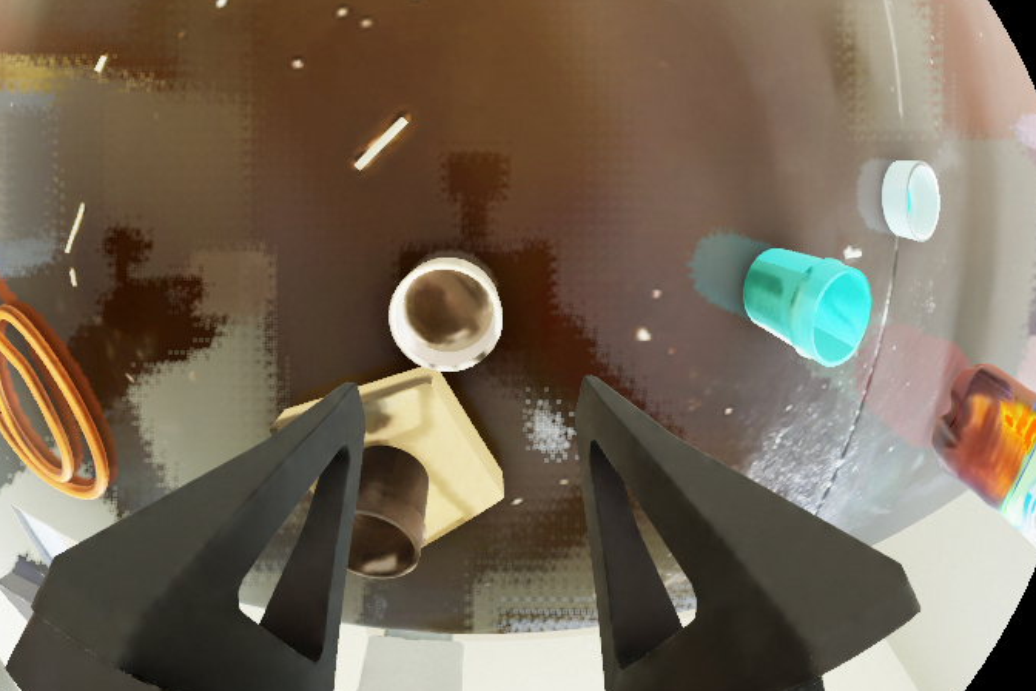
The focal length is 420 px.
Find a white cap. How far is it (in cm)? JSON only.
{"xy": [429, 330], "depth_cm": 14.1}
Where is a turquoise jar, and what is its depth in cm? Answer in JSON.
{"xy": [836, 301], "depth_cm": 11.4}
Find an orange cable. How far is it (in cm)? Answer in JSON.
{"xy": [48, 409], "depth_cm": 15.2}
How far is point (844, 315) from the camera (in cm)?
11.0
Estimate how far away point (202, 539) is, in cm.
3.7
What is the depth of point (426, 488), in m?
0.135
